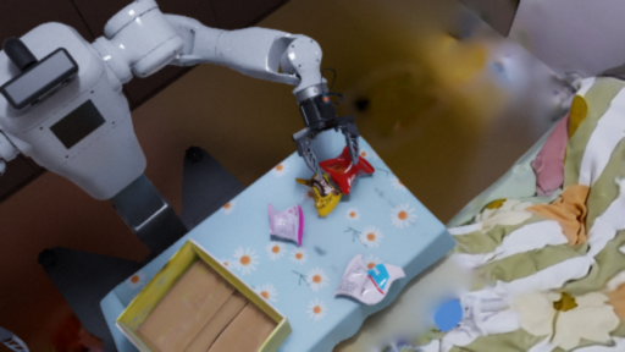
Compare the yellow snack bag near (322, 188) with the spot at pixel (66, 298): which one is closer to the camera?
The yellow snack bag near (322, 188).

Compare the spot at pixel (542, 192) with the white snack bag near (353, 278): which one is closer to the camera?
The white snack bag near (353, 278).

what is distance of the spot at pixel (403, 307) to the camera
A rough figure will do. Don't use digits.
One hundred sixty-nine centimetres.

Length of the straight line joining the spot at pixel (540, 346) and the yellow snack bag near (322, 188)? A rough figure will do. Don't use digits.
Sixty-seven centimetres.

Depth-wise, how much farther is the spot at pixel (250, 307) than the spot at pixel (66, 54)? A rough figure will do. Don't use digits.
Forty-seven centimetres.

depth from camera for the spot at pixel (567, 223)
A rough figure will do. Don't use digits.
One hundred seventy-one centimetres.

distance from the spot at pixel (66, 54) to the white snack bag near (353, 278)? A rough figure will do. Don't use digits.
Seventy-nine centimetres.

